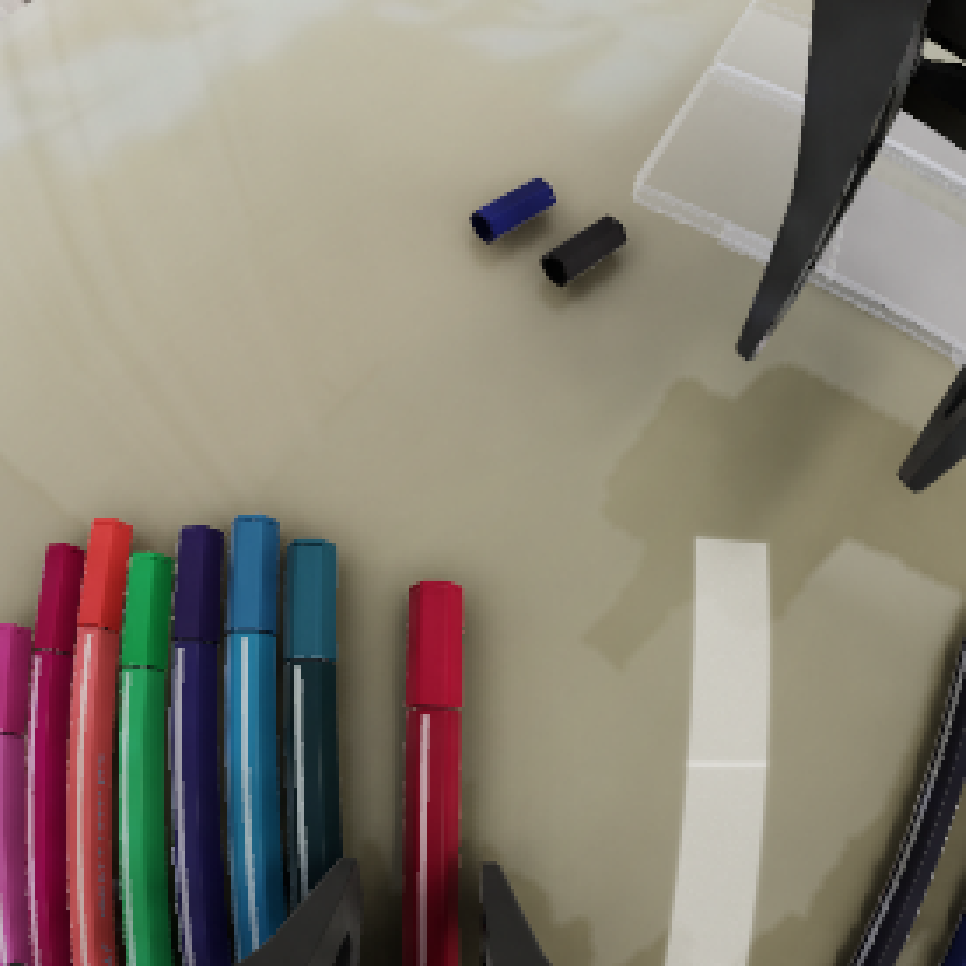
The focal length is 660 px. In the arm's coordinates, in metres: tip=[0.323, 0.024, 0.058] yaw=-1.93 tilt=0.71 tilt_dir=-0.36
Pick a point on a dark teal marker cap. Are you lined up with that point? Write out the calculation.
Dark teal marker cap: at (313, 603)
Where the gripper would land if lowered straight down: (423, 873)
Error right in the picture ~ -0.023 m
Error up in the picture ~ 0.056 m
Picture right, in the arm's axes = (cos(yaw), sin(yaw)) = (cos(-1.93), sin(-1.93)) = (-0.352, -0.936)
Picture up, in the arm's axes = (-sin(yaw), cos(yaw)) = (0.936, -0.352)
Move = error right * picture right + error up * picture up = -0.023 * (-0.352, -0.936) + 0.056 * (0.936, -0.352) = (0.061, 0.002) m
Goal = tip + move = (0.323, 0.024) + (0.061, 0.002) = (0.384, 0.026) m
Distance to move = sqrt(0.061**2 + 0.002**2) = 0.061 m
Lined up (within 0.02 m)? 0.061 >= 0.02, so no
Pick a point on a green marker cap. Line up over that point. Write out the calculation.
Green marker cap: at (148, 635)
Where the gripper would land if lowered straight down: (423, 873)
Error right in the picture ~ -0.060 m
Error up in the picture ~ 0.047 m
Picture right, in the arm's axes = (cos(yaw), sin(yaw)) = (cos(-1.93), sin(-1.93)) = (-0.352, -0.936)
Picture up, in the arm's axes = (-sin(yaw), cos(yaw)) = (0.936, -0.352)
Move = error right * picture right + error up * picture up = -0.060 * (-0.352, -0.936) + 0.047 * (0.936, -0.352) = (0.065, 0.040) m
Goal = tip + move = (0.323, 0.024) + (0.065, 0.040) = (0.388, 0.064) m
Distance to move = sqrt(0.065**2 + 0.040**2) = 0.076 m
Lined up before the move (within 0.02 m)? 0.076 >= 0.02, so no
